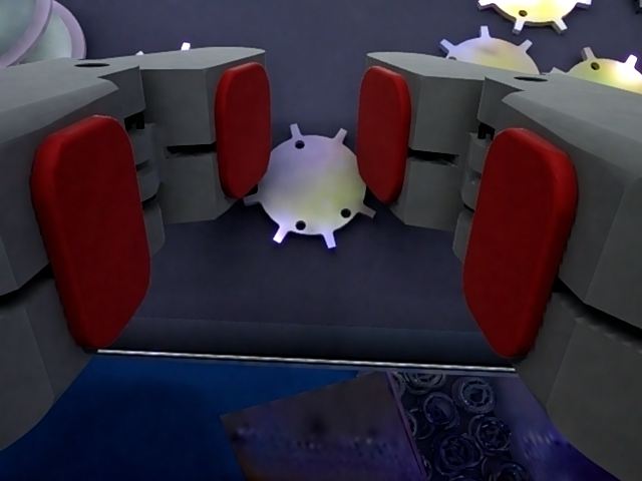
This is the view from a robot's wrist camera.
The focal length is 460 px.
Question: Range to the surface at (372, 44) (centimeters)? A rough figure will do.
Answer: Its depth is about 17 centimeters.

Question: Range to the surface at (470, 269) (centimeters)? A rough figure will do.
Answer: Its depth is about 8 centimeters.

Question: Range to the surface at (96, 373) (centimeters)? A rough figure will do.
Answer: Its depth is about 85 centimeters.

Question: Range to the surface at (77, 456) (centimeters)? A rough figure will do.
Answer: Its depth is about 81 centimeters.

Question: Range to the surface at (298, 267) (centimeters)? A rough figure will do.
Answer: Its depth is about 14 centimeters.

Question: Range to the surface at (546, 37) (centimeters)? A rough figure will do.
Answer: Its depth is about 17 centimeters.

